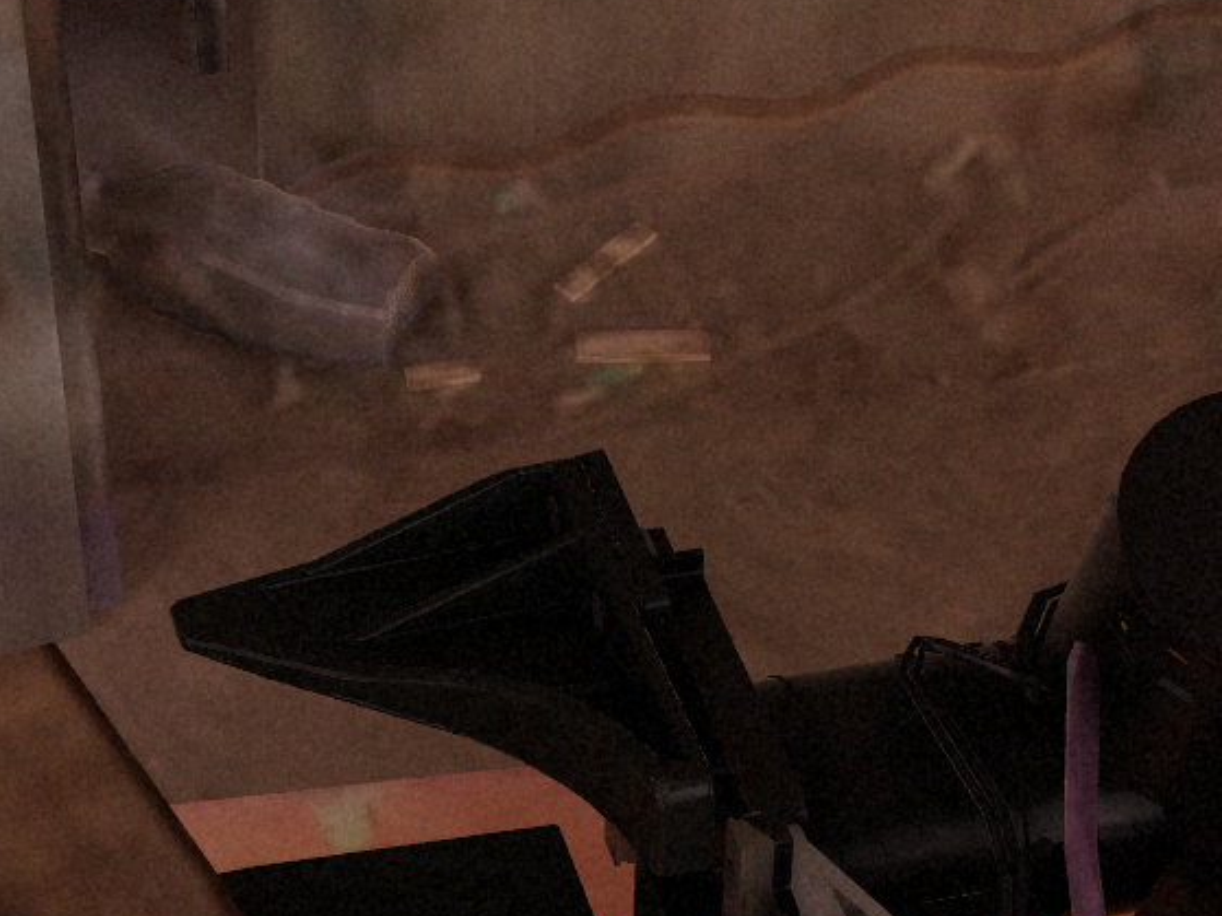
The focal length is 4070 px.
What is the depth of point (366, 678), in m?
0.755
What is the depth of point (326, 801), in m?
0.909
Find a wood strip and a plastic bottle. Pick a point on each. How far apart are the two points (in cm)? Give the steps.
Wood strip: pixel (77, 842), depth ≈ 76.2 cm
Plastic bottle: pixel (204, 278), depth ≈ 120.0 cm
Difference across the image ≈ 14.7 cm
Depth difference = 120.0 − 76.2 = 43.8 cm
Straight-line distance = √(difference across the image² + depth difference²) = √(14.7² + 43.8²) = 46.2 cm
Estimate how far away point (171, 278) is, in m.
1.206
